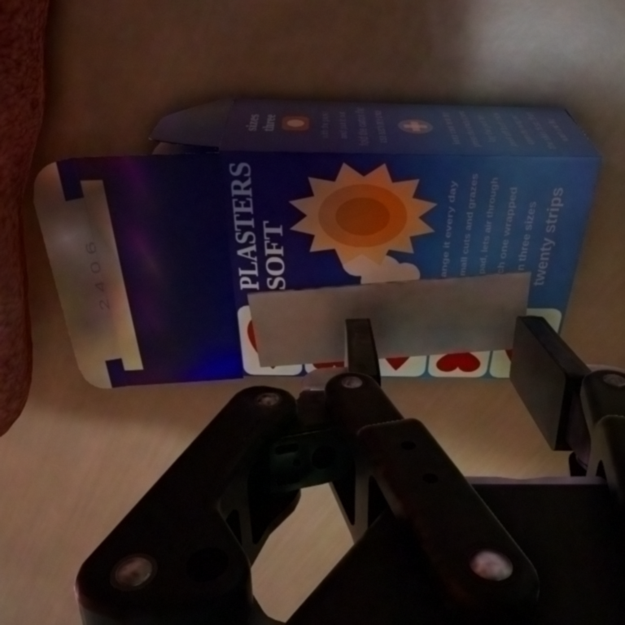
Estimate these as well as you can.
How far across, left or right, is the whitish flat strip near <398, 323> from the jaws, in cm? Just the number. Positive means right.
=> -1.2
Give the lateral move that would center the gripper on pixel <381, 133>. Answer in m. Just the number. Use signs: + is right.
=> -0.020
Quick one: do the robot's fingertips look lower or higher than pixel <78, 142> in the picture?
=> lower
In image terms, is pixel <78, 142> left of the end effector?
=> yes
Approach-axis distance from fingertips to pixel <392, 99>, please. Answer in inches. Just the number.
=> 1.3
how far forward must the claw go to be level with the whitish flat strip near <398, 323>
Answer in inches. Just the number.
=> 0.2
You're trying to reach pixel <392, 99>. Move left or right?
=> left
